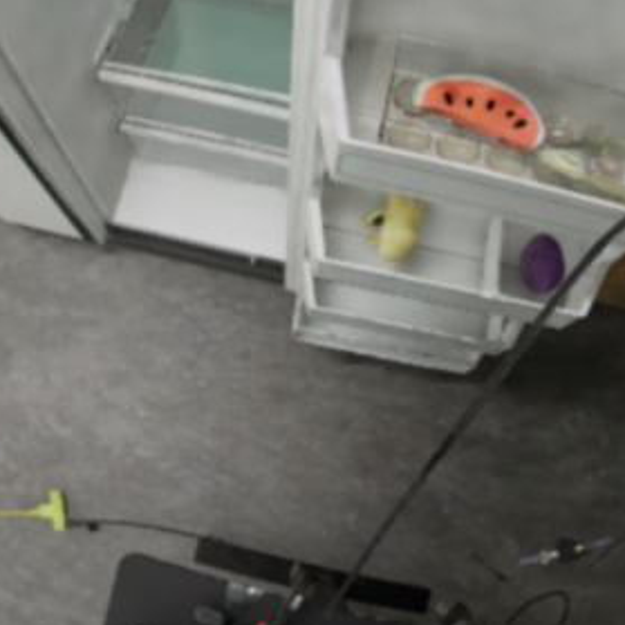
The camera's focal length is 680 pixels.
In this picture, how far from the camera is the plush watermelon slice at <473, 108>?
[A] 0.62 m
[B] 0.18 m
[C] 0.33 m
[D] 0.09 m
A

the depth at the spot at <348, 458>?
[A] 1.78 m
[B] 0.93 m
A

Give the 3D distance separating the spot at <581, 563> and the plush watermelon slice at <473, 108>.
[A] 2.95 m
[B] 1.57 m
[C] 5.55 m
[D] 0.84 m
B

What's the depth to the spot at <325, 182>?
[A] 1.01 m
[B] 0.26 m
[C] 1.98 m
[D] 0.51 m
A

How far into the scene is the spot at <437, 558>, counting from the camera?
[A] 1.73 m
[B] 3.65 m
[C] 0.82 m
A

